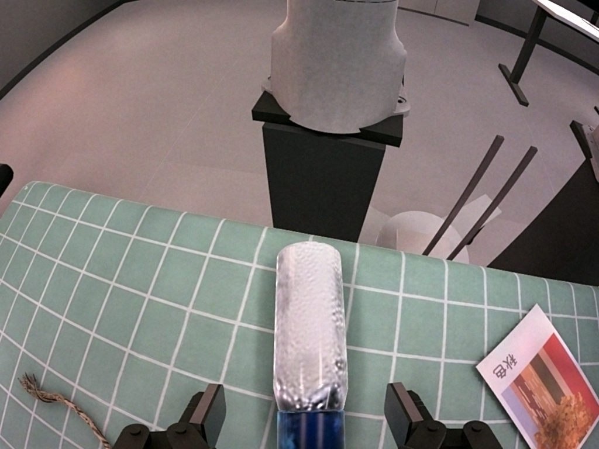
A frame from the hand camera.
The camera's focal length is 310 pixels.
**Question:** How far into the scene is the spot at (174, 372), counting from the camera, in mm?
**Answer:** Depth: 193 mm.

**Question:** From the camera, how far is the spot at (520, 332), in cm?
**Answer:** The spot at (520, 332) sits about 20.1 cm away.

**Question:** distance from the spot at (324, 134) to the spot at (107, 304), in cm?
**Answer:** About 27.6 cm, straight-line.

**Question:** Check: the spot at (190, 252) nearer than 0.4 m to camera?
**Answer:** Yes

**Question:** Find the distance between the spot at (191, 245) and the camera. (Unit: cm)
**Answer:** I'd estimate 25.0 cm.

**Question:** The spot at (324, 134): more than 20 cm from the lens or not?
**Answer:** Yes

